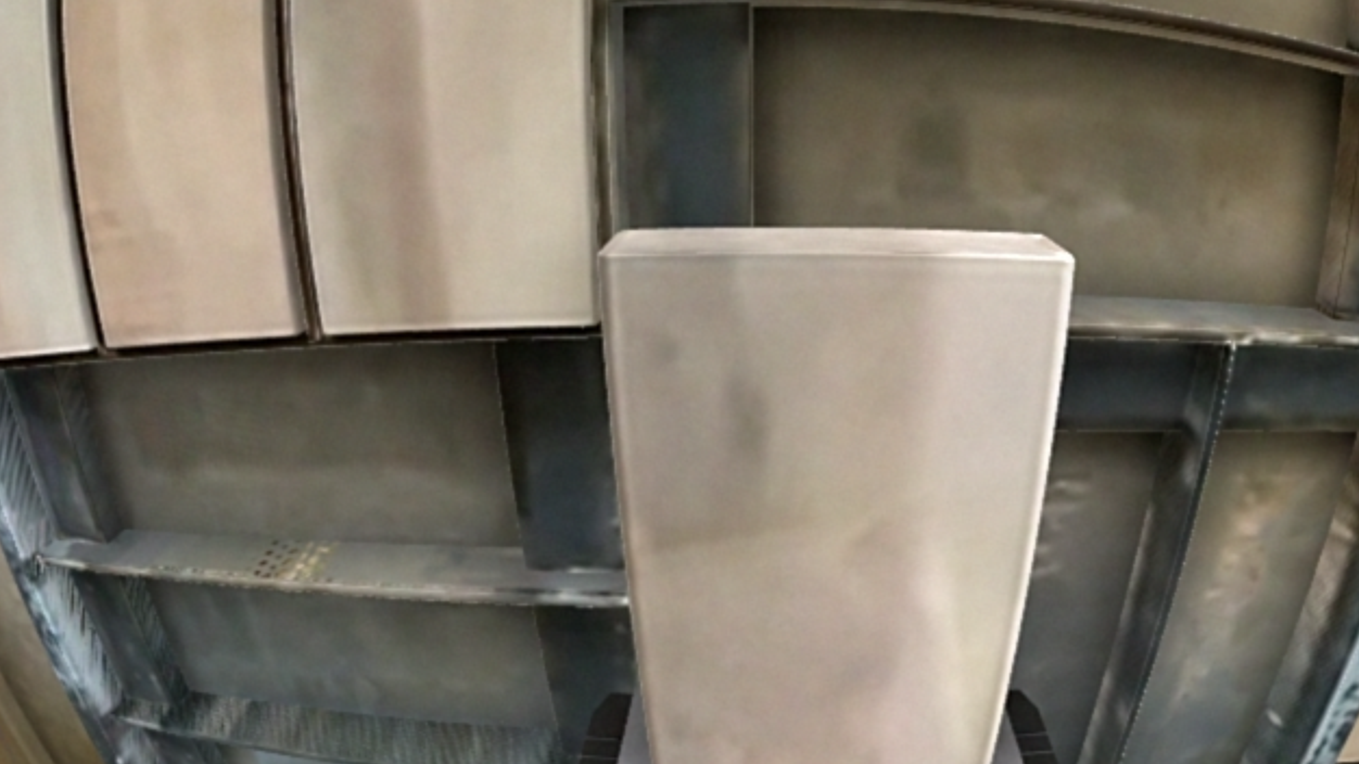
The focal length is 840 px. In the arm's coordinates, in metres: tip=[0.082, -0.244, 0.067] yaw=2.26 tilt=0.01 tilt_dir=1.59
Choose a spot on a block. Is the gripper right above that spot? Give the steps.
Block: at (170, 118)
Where the gripper would land: (812, 678)
Gap right in the picture: about -0.102 m
Gap up in the picture: about 0.103 m
Picture right, in the arm's axes = (cos(yaw), sin(yaw)) = (cos(2.26), sin(2.26)) = (-0.636, 0.772)
Picture up, in the arm's axes = (-sin(yaw), cos(yaw)) = (-0.772, -0.636)
Move = gap right * picture right + gap up * picture up = -0.102 * (-0.636, 0.772) + 0.103 * (-0.772, -0.636) = (-0.015, -0.144) m
Target = tip + move = (0.082, -0.244) + (-0.015, -0.144) = (0.067, -0.388) m
Length of the move = sqrt((-0.015)^2 + (-0.144)^2) = 0.145 m
Lined up (within 0.02 m)? 0.145 >= 0.02, so no
